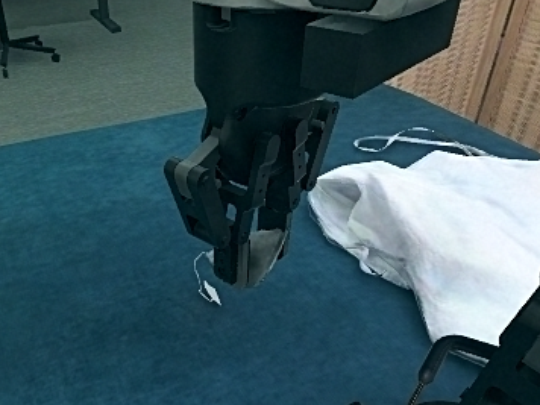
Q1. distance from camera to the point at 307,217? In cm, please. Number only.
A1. 62.5

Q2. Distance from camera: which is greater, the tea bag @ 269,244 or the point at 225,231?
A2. tea bag @ 269,244

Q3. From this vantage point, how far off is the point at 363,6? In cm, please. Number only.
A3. 23.7

